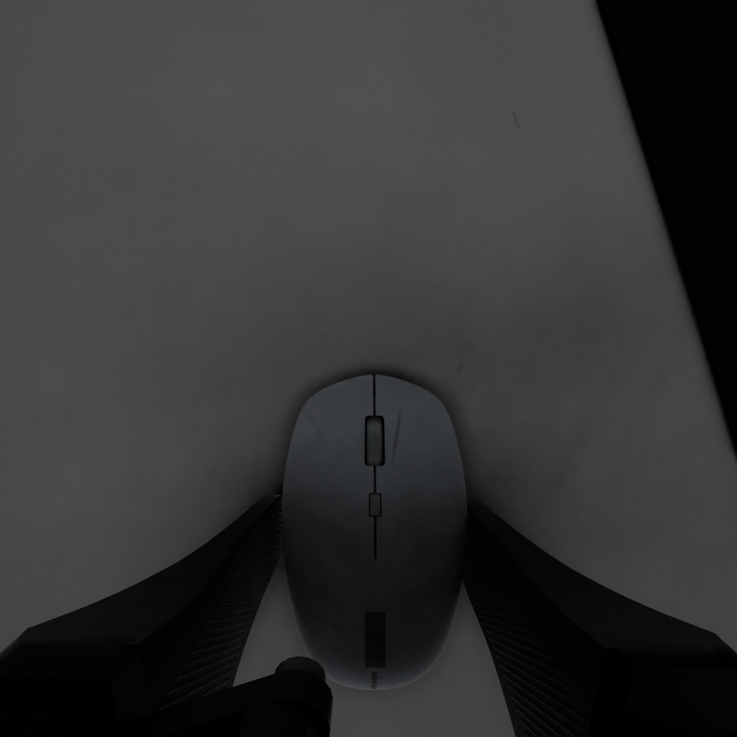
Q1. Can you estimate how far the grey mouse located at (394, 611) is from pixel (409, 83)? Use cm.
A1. 19.8 cm

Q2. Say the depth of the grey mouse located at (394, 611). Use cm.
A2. 8.2 cm

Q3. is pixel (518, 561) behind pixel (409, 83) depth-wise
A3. nope

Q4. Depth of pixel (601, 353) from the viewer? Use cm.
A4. 12.3 cm

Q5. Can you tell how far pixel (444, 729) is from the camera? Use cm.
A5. 11.1 cm

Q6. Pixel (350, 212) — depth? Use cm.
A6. 12.7 cm

